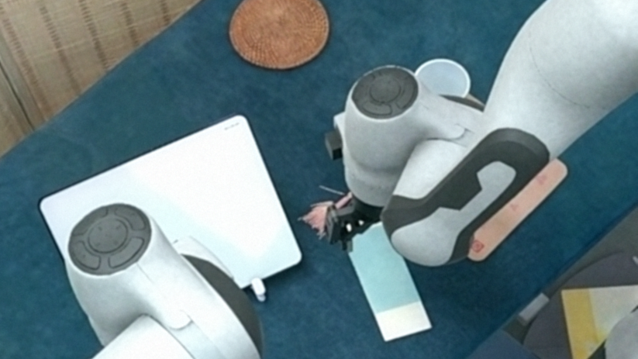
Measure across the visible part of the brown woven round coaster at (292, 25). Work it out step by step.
Real span ≈ 15.2 cm
Edge pixels: (230, 27), (328, 27)
Apparent span = 328 - 230 = 98 px
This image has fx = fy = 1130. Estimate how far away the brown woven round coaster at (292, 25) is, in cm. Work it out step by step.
Depth = focal length · real span / apparent span = 1130 · 15.2 / 98 = 175.3 cm
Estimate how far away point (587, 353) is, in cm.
214.3
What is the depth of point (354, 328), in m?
1.52
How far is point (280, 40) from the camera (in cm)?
172.3
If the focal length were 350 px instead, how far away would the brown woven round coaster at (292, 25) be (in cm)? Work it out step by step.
Depth = focal length · real span / apparent span = 350 · 15.2 / 98 = 54.3 cm
